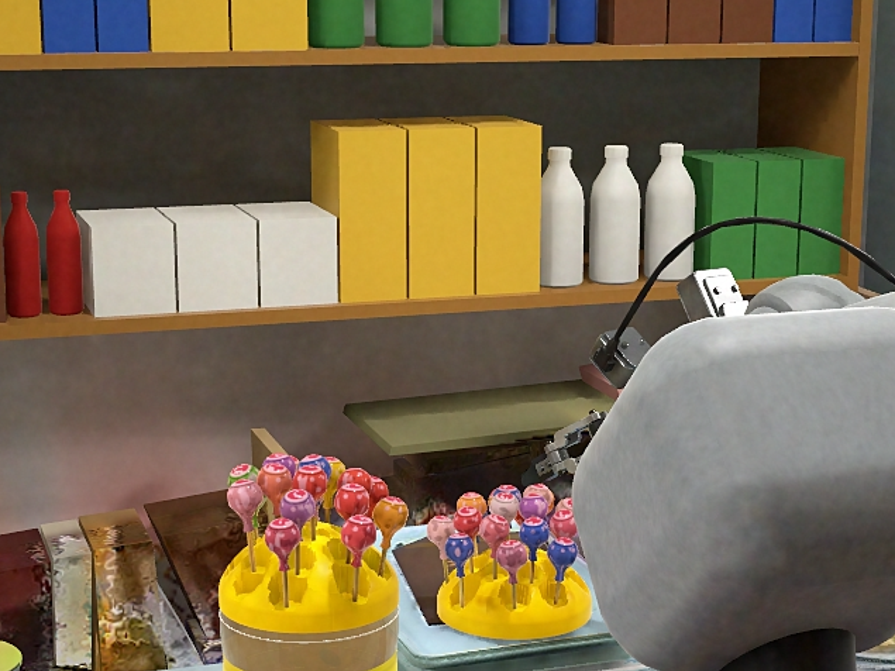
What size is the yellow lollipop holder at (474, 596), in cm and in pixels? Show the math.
True size ~ 13.9 cm
Opposite edges: (499, 486), (518, 639)
Size in pixels = sqrt((518 - 499)**2 + (639 - 486)**2) = 154 px
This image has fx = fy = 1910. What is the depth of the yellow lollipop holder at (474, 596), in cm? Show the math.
Depth = focal length * true size / size in pixels = 1910 * 13.9 / 154 = 172.4 cm
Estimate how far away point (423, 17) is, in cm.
246.8
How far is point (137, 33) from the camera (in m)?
2.347
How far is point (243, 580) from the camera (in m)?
1.410
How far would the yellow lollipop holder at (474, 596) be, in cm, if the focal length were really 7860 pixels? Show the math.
Depth = focal length * true size / size in pixels = 7860 * 13.9 / 154 = 709.4 cm
